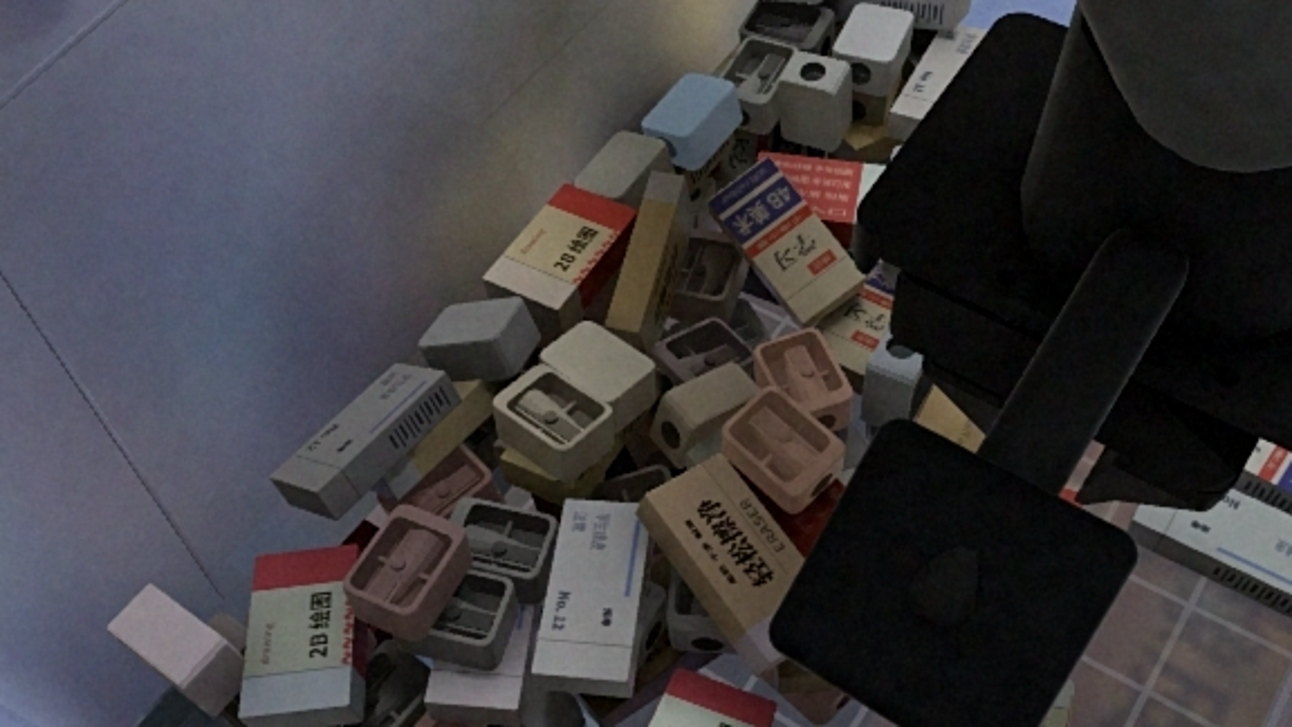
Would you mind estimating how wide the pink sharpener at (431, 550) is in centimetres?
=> 2.4
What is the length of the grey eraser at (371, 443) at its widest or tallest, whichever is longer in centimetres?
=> 5.3
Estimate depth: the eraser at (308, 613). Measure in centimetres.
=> 28.3
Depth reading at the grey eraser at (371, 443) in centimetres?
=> 29.2
